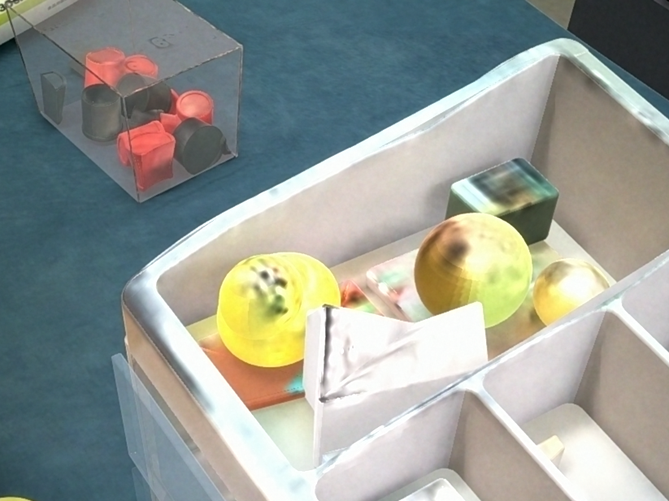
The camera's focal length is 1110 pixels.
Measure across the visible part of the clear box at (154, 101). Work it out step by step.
Actual size ≈ 12.7 cm
Opposite edges: (35, 101), (239, 101)
Apparent size = 239 - 35 = 204 px
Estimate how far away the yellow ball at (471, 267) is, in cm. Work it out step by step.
Actual size ≈ 3.3 cm
Opposite edges: (417, 255), (530, 281)
Apparent size = sqrt((530 - 417)^2 + (281 - 255)^2) = 116 px
Distance from the camera = focal length * actual size / apparent size = 1110 * 3.3 / 116 = 31.6 cm
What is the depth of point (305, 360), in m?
0.306
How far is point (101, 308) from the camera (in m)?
0.578
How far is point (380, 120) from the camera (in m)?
0.725
